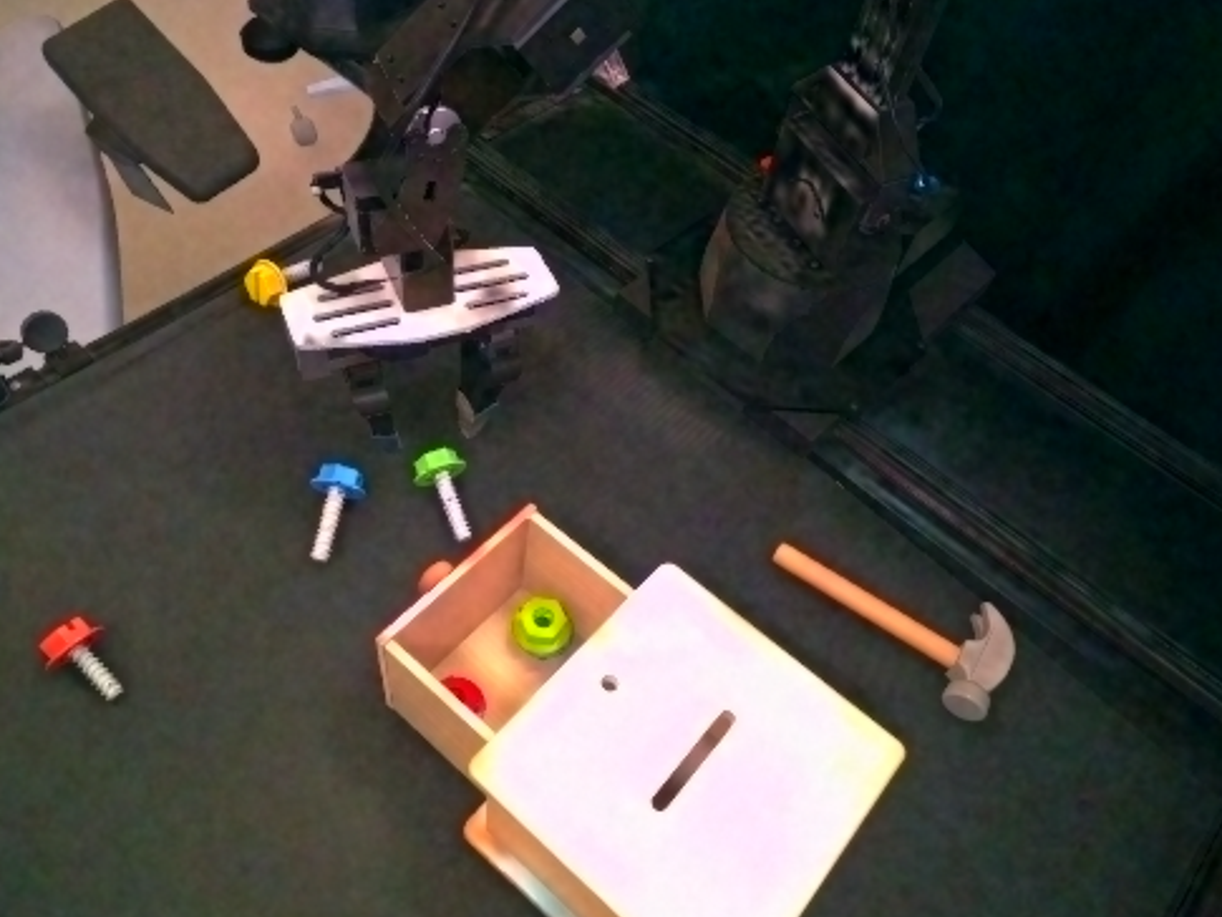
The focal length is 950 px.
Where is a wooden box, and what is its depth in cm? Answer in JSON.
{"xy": [749, 762], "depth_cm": 43.8}
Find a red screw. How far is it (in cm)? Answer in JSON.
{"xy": [59, 651], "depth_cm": 51.6}
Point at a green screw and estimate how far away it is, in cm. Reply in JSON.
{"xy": [442, 469], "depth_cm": 61.1}
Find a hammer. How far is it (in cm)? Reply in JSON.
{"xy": [976, 678], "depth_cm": 57.0}
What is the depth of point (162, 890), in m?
0.480
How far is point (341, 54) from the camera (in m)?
0.850
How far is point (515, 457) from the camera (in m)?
0.654
